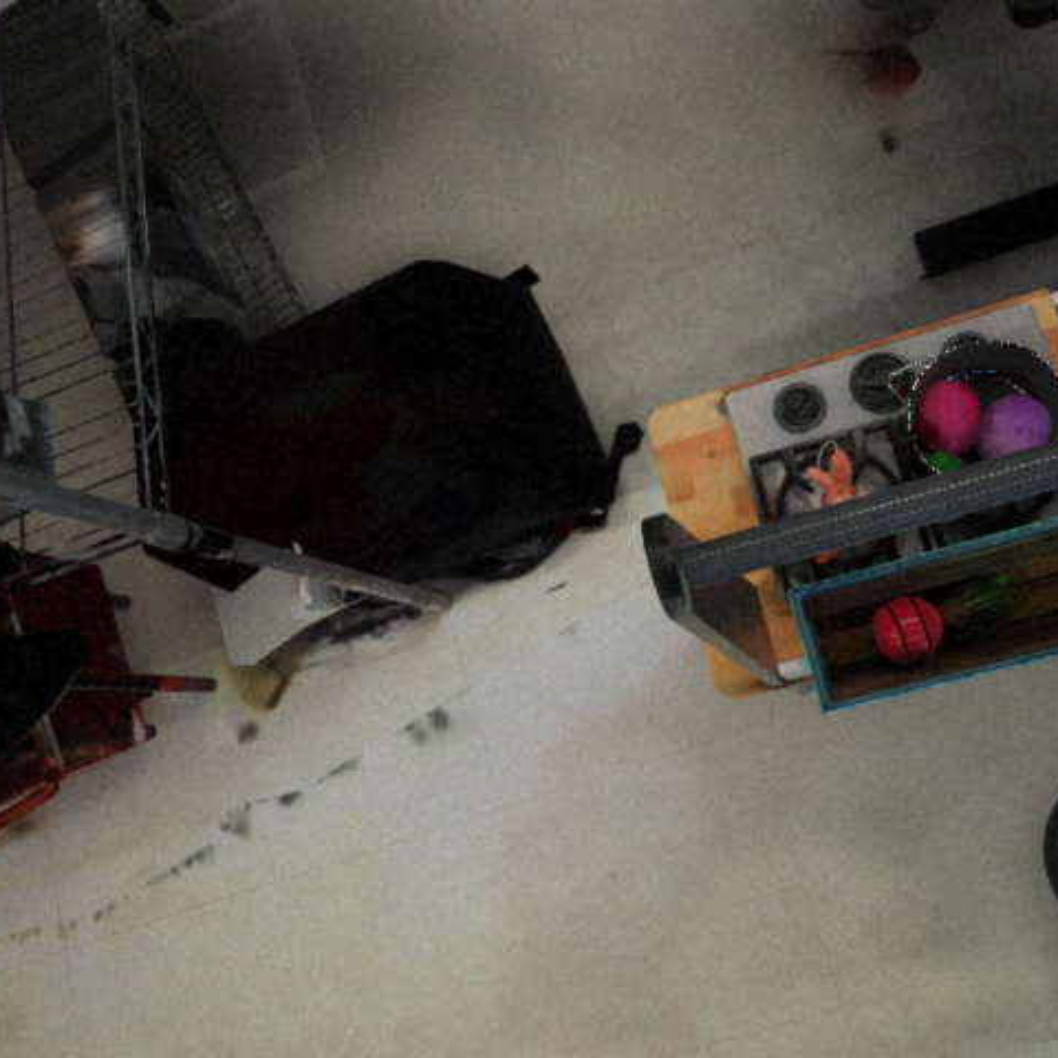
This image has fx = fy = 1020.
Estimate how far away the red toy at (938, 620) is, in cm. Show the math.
Real span ≈ 10.2 cm
Endpoints: (875, 637), (1007, 602)
Apparent span = √((1007 - 875)² + (637 - 602)²) = 137 px
Depth = focal length · real span / apparent span = 1020 · 10.2 / 137 = 75.9 cm
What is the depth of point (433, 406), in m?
1.305
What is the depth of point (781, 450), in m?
0.951
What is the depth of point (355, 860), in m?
1.615
